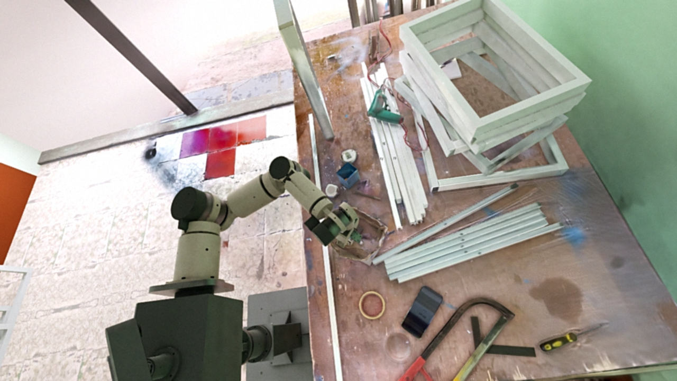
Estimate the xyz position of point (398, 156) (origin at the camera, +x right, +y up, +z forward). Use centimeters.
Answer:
(26.5, 14.8, 119.0)

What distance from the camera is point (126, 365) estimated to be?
0.451 m

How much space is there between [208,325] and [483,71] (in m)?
1.415

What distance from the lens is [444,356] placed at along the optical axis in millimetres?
885

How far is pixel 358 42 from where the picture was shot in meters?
1.574

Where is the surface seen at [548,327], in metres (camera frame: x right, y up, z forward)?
(0.670, -0.436, 0.861)

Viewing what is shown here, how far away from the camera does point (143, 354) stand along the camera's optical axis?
18.53 inches

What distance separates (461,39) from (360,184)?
0.972 m

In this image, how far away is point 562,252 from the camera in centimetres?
93.7

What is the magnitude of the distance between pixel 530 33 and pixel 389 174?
2.313ft

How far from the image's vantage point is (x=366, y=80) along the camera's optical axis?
1385 mm

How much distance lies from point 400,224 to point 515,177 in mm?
474

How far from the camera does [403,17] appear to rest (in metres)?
1.581

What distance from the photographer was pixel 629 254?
35.26 inches

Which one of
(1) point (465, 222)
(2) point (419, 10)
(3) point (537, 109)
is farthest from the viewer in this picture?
(2) point (419, 10)

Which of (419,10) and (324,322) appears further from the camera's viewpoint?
(419,10)

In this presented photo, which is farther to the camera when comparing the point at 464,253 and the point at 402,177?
the point at 402,177
